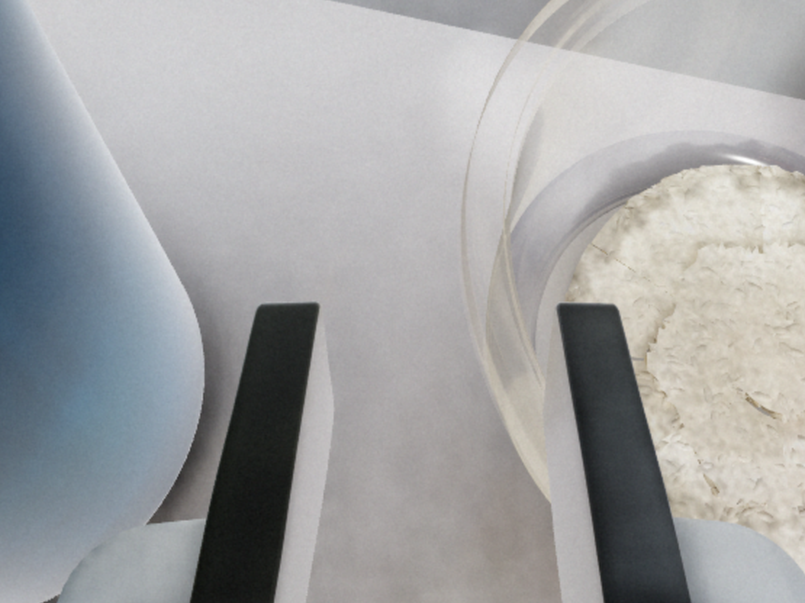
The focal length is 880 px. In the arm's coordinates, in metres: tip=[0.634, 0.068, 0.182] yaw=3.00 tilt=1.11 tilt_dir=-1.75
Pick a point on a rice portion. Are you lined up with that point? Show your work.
Rice portion: at (665, 234)
Spot straight below the gripper: (396, 471)
Offset right in the picture ≈ 0.064 m
Offset up in the picture ≈ 0.056 m
Picture right, in the arm's axes = (cos(yaw), sin(yaw)) = (cos(3.00), sin(3.00)) = (-0.990, 0.141)
Picture up, in the arm's axes = (-sin(yaw), cos(yaw)) = (-0.141, -0.990)
Move = offset right × picture right + offset up × picture up = 0.064 × (-0.990, 0.141) + 0.056 × (-0.141, -0.990) = (-0.071, -0.046) m
Goal = tip + move = (0.634, 0.068) + (-0.071, -0.046) = (0.563, 0.022) m
Distance to move = √((-0.071)² + (-0.046)²) = 0.085 m
Lined up (within 0.02 m)? 0.085 ≥ 0.02, so no
